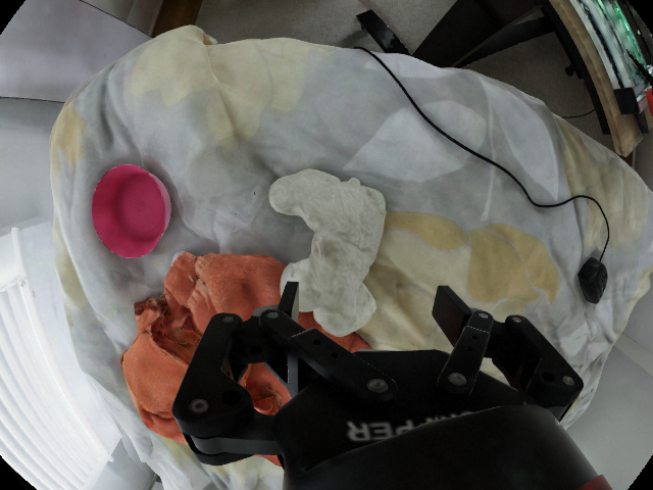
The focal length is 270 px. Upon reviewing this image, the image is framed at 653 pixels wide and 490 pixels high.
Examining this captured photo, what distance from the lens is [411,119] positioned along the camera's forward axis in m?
0.264

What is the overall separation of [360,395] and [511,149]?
1.126 ft

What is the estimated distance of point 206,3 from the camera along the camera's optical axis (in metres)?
0.749

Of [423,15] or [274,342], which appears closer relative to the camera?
[274,342]

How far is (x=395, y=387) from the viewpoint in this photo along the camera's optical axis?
0.066 meters

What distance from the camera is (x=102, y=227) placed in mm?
272

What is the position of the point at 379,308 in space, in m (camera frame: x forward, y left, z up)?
(0.330, -0.067, -0.081)

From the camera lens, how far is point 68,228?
254 mm

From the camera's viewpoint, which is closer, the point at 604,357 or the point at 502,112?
the point at 502,112

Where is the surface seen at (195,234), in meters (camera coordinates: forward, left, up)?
(0.333, 0.178, 0.015)

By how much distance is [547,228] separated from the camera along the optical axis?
30.9 centimetres

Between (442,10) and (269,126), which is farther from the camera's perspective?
(442,10)

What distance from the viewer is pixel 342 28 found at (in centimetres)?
80.8

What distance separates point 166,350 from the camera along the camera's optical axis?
0.887ft

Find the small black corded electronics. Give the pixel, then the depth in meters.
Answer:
[594, 273], 0.315 meters

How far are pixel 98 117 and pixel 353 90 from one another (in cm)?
35.0

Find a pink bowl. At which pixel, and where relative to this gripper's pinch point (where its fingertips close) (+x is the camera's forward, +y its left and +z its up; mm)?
(129, 195), offset (131, 303, 99)

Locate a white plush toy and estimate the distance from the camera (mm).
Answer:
(356, 218), 240 mm

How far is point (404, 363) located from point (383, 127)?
0.255 meters

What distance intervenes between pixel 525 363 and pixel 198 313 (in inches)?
12.77
